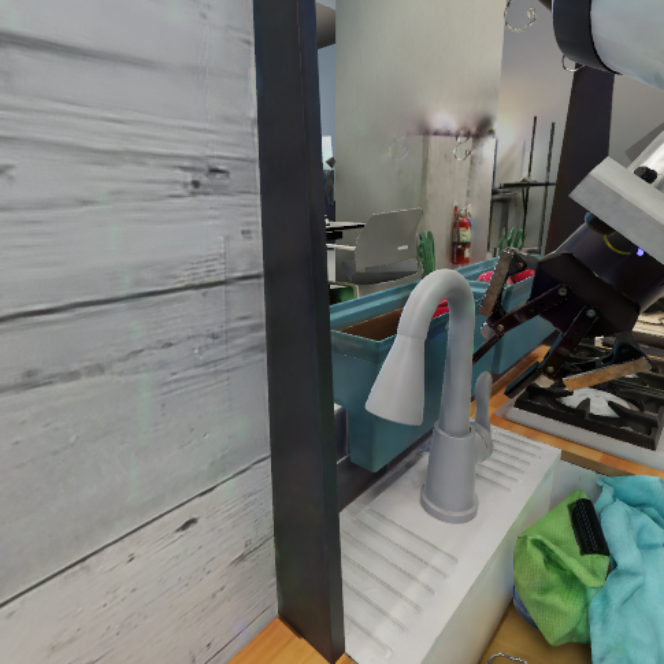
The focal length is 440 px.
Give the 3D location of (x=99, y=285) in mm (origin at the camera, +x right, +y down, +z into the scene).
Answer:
(-97, -20, 176)

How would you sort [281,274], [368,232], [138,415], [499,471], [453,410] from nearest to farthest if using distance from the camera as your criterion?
[138,415], [281,274], [453,410], [499,471], [368,232]

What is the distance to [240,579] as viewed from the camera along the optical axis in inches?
10.78

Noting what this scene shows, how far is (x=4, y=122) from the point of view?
5.46 inches

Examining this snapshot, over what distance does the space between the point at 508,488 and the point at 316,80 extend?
1.300ft

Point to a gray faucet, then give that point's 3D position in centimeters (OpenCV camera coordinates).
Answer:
(394, 389), at (4.0, 3.5, 28.4)

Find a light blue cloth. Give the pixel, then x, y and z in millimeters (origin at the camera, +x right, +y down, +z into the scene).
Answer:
(661, 652), at (248, 238, 364)

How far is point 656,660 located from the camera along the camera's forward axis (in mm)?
352

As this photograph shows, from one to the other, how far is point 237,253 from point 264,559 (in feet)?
0.635

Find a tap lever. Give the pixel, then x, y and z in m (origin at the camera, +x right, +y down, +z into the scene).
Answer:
(479,393), at (0.136, 0.054, 0.415)

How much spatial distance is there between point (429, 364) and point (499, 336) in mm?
65

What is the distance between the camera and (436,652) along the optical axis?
0.307 metres

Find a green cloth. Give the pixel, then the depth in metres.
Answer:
(567, 544), 0.394 metres

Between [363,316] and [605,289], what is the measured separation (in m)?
0.209

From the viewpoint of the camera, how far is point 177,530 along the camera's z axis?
0.232 m

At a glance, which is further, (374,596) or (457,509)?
(457,509)

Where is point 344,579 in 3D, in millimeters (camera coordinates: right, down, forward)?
(8, 177, 335)

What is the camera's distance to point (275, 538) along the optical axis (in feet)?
0.946

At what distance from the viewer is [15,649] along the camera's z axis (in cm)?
18.4

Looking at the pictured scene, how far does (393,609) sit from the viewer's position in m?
0.313

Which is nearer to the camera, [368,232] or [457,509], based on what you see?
[457,509]
